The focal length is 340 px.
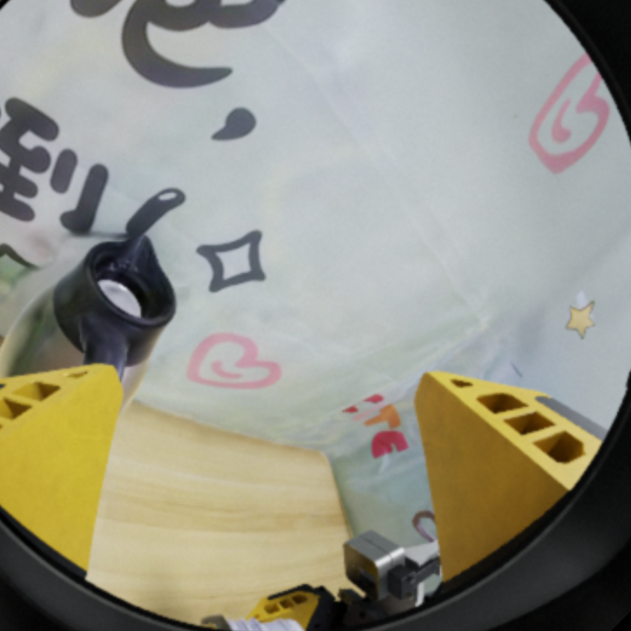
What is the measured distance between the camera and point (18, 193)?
0.579 feet

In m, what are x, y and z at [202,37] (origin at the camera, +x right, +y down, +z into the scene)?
(-0.064, -0.164, 0.145)

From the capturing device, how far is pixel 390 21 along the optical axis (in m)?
0.168

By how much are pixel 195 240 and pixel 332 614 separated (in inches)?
13.19

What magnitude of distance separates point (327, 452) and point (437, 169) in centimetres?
65.3

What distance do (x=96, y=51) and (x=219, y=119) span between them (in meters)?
0.099

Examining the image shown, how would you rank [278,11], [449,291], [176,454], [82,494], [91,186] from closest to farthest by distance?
1. [82,494]
2. [278,11]
3. [91,186]
4. [449,291]
5. [176,454]

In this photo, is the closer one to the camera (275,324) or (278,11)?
(278,11)

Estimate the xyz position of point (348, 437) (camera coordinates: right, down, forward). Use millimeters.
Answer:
(74, 262, 701)

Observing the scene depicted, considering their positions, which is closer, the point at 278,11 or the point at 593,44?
the point at 593,44

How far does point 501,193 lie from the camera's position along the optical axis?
313mm

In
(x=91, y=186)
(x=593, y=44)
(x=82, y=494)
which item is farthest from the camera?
(x=91, y=186)

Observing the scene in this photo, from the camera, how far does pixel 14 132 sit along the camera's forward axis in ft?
0.481

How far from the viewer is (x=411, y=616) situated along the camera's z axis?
0.035 ft

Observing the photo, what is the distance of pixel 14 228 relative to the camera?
196mm

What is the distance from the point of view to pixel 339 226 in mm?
295

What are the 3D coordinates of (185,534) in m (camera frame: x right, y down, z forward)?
(-0.159, 0.297, 0.364)

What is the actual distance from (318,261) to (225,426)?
0.375 m

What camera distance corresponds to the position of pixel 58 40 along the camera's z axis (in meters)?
0.117

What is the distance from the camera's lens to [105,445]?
84 millimetres

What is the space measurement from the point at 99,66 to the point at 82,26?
0.033 m

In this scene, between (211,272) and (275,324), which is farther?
(275,324)

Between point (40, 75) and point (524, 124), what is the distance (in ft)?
1.374
